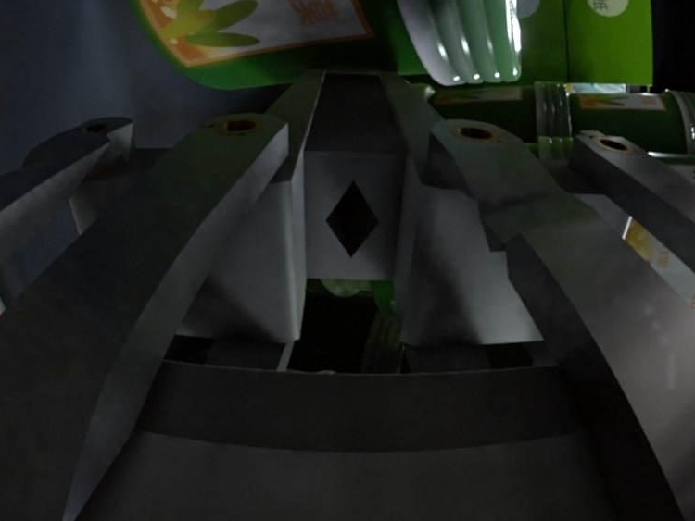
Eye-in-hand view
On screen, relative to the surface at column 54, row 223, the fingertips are higher.
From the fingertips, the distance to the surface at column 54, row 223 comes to 12 cm.
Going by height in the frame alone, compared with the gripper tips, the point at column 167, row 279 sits lower.
